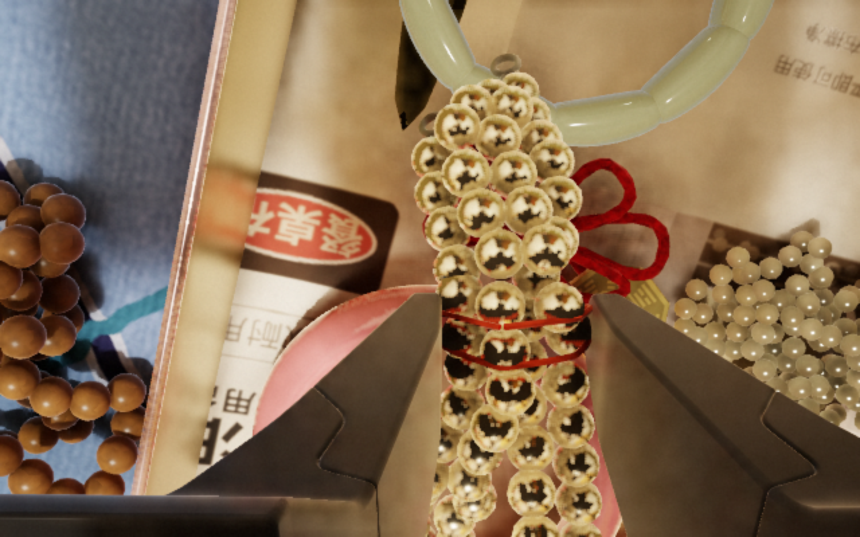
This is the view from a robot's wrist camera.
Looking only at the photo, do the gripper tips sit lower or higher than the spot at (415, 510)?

Higher

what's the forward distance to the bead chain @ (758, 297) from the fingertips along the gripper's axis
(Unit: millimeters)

32 millimeters

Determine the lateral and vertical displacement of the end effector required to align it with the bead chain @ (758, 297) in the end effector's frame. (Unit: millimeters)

53 millimeters to the right and 12 millimeters down

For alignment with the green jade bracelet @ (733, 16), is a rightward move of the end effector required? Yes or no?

Yes

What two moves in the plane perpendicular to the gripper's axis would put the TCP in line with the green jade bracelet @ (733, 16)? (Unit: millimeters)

40 millimeters to the right and 39 millimeters up

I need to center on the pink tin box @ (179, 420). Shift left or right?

Left

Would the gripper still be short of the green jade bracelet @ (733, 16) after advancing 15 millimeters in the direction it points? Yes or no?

Yes

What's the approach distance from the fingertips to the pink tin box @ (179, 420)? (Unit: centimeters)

1.0 centimeters

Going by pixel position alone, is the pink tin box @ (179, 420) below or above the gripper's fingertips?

Below

